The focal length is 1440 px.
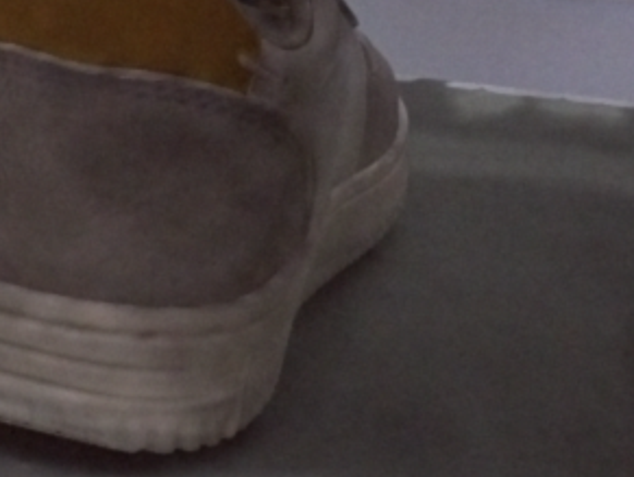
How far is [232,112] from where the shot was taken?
0.624 feet

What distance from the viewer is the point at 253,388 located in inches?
8.23

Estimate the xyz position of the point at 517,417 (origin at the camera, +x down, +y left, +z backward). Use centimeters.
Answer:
(2.8, -3.1, -23.1)

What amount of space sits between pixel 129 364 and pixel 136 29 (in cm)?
4.5

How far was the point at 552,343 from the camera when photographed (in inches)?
10.17

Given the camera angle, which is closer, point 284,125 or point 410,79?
point 284,125

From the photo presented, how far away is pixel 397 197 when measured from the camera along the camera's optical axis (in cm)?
29.6

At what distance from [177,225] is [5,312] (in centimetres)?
2.6

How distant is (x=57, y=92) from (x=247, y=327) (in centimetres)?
4.4

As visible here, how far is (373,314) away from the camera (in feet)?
0.855

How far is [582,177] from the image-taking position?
34.1 cm

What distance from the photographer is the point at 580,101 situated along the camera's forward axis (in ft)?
1.198

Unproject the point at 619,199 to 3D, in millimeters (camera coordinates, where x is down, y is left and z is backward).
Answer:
(-9, -68, -333)

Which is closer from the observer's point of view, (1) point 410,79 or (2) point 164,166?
(2) point 164,166

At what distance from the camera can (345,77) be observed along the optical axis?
9.05 inches

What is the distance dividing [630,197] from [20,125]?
0.608ft
